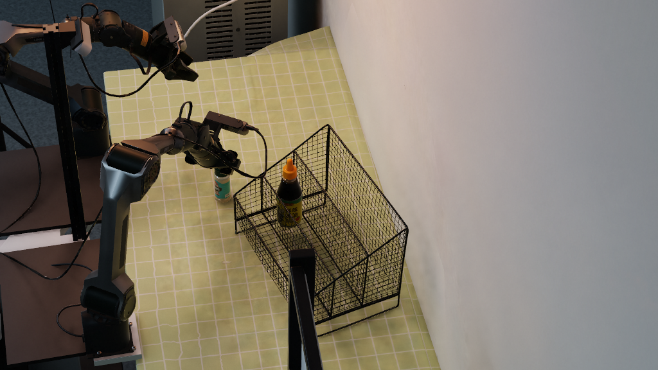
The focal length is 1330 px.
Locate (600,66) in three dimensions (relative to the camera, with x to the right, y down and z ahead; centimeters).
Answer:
(33.8, -14.8, 165.8)

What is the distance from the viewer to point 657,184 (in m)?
1.525

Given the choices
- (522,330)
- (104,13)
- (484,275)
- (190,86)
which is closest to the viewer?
(522,330)

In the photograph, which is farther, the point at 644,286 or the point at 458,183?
the point at 458,183

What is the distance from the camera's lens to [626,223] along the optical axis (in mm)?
1631

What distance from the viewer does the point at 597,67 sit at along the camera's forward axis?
5.469ft

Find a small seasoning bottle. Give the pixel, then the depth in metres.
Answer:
[225, 193], 3.025 metres

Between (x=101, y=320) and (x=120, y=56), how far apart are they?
2170 millimetres

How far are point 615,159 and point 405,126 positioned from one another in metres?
1.165

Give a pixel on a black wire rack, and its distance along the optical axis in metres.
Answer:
(326,178), 2.992 metres

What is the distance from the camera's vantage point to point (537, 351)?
2.047 m

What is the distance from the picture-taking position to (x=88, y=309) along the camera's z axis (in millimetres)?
2643

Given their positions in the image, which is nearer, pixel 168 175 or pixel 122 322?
pixel 122 322

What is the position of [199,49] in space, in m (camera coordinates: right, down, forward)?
(-0.350, -0.367, 3.600)

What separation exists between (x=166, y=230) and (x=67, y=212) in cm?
22.3

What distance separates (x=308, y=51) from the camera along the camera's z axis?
347.5 cm

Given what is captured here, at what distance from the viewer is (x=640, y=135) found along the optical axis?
155.6cm

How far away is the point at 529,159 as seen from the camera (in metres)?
1.982

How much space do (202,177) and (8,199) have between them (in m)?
0.442
